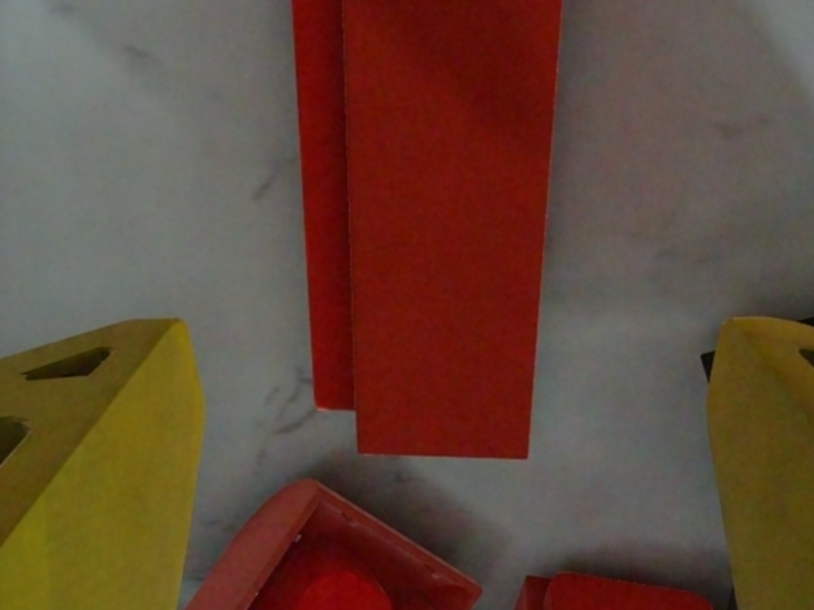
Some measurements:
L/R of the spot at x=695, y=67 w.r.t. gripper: right
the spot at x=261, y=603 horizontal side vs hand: left
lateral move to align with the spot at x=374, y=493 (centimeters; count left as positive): +1.2
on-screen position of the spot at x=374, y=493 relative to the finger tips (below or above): below
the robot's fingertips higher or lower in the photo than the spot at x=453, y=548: higher
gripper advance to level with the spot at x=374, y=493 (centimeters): 2.8
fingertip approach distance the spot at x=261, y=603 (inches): 0.7
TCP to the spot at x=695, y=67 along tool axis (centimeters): 3.7
